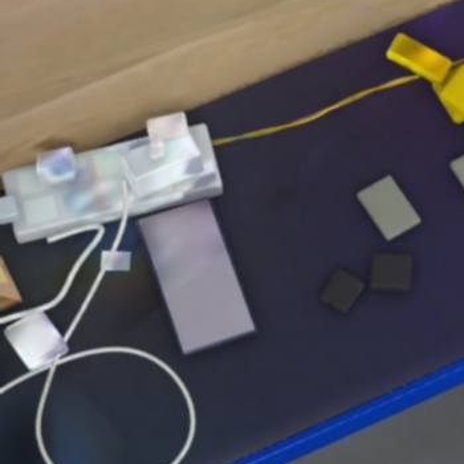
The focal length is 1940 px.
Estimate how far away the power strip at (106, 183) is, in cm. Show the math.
Physical size ≈ 8.2 cm
Edges: (97, 148), (115, 219)
Size in pixels = √((115 - 97)² + (219 - 148)²) = 73 px
Distance = focal length · physical size / size in pixels = 1940 · 8.2 / 73 = 217.9 cm
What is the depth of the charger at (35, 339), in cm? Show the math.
Physical size ≈ 5.5 cm
Edges: (21, 319), (51, 361)
Size in pixels = √((51 - 21)² + (361 - 319)²) = 52 px
Distance = focal length · physical size / size in pixels = 1940 · 5.5 / 52 = 205.2 cm
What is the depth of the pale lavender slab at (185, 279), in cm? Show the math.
Physical size ≈ 8.3 cm
Edges: (159, 289), (233, 263)
Size in pixels = √((233 - 159)² + (289 - 263)²) = 78 px
Distance = focal length · physical size / size in pixels = 1940 · 8.3 / 78 = 206.4 cm
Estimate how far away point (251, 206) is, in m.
2.12
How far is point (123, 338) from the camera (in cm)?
204.9
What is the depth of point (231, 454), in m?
2.00
